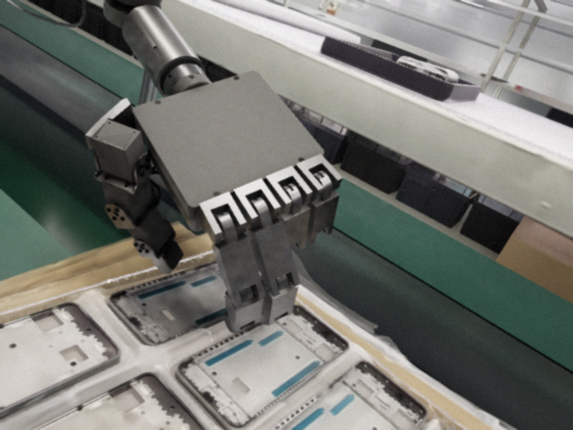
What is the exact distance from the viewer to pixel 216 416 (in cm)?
33.7

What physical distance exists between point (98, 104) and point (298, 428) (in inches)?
56.26

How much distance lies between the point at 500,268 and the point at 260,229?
124.2cm

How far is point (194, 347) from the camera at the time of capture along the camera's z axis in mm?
395

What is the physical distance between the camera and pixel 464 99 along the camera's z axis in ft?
1.902

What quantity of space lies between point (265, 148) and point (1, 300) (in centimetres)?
25.3

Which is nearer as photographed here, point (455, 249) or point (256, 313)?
point (256, 313)

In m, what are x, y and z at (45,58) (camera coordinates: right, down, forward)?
(-0.944, -0.613, 1.776)

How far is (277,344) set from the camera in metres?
0.431

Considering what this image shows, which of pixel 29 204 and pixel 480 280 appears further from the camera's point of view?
pixel 480 280

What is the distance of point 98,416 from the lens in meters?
0.307

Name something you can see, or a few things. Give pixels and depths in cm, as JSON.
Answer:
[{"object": "black parts tray", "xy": [430, 85], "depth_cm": 47.9}]

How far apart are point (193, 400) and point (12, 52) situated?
1.823 meters

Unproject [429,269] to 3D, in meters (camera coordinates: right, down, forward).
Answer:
(0.380, 0.146, 1.204)

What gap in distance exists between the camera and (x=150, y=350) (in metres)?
0.369

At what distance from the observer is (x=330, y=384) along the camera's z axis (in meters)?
0.400

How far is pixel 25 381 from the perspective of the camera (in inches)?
12.33
